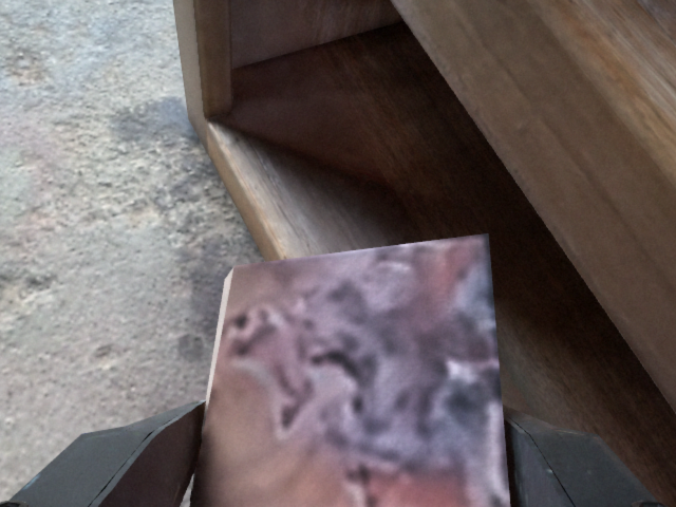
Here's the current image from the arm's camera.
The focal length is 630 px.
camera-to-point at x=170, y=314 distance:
0.60 meters.
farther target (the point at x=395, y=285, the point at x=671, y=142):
The point at x=671, y=142.
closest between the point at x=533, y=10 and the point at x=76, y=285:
The point at x=533, y=10.
